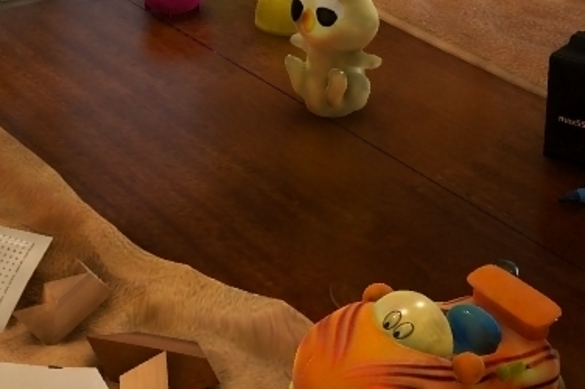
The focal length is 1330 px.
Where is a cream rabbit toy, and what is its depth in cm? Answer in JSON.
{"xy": [344, 30], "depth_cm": 85.7}
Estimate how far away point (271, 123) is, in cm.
89.2
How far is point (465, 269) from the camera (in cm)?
71.5
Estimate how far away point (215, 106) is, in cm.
92.2
